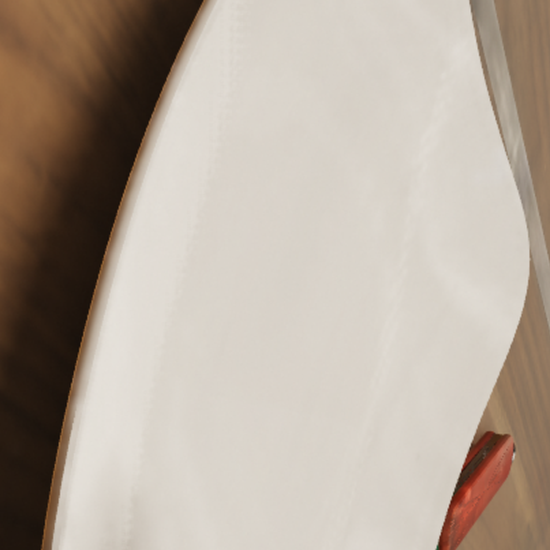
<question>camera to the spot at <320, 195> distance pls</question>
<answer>Its depth is about 0.248 m.</answer>
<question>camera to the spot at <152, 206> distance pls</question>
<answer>Its depth is about 0.158 m.</answer>
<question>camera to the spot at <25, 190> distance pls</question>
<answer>Its depth is about 0.159 m.</answer>
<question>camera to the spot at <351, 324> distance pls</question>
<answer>Its depth is about 0.277 m.</answer>
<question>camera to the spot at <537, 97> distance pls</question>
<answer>Its depth is about 0.461 m.</answer>
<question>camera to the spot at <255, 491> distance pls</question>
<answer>Its depth is about 0.235 m.</answer>
